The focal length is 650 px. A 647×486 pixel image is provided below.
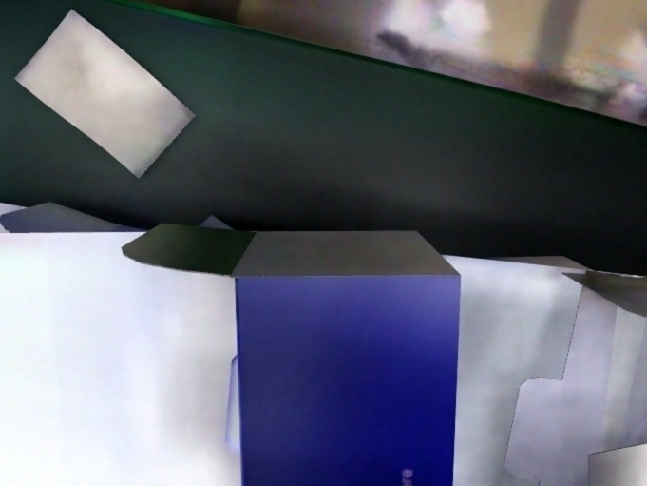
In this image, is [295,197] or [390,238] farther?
[295,197]

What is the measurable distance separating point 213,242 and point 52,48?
0.488 ft

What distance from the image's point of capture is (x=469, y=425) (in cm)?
24.3

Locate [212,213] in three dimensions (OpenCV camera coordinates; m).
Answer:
(-0.052, -0.014, 0.303)

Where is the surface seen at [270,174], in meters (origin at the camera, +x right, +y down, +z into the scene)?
(-0.025, -0.031, 0.300)

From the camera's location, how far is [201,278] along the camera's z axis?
0.756ft

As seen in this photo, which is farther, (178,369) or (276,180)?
(276,180)

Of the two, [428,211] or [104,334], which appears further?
[428,211]

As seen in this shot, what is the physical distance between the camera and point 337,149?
29.9 cm

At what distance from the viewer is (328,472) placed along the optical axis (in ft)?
0.546

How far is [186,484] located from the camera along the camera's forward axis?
244 millimetres

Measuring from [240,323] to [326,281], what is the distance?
24 mm

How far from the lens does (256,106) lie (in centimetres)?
29.5

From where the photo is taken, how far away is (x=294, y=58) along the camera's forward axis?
292mm

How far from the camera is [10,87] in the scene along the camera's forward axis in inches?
11.50

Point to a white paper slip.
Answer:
(123, 112)

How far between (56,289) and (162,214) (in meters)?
0.081

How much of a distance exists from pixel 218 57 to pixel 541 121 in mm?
148
